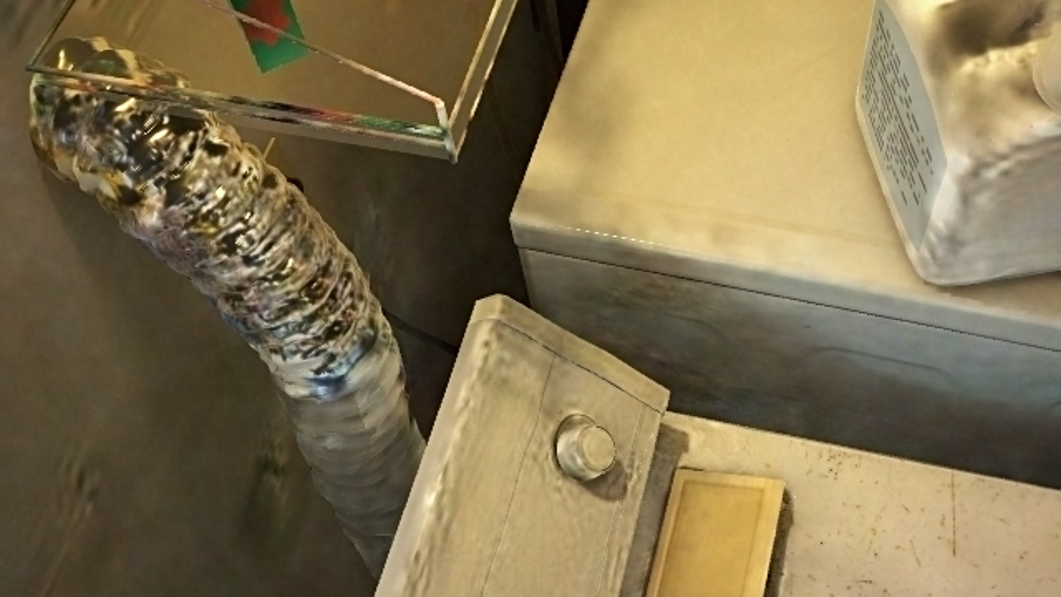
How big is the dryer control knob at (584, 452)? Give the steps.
Actual span: about 4.3 cm
Endpoints: (557, 452), (616, 452)
Span in pixels = 616 - 557 = 59 px
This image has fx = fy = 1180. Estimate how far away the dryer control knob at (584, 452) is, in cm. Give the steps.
Depth = focal length * actual span / span in pixels = 1180 * 4.3 / 59 = 86.0 cm
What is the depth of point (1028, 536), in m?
0.886
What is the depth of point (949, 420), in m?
1.052
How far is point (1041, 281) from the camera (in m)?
0.899
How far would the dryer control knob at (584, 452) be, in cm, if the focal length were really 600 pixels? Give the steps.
Depth = focal length * actual span / span in pixels = 600 * 4.3 / 59 = 43.7 cm
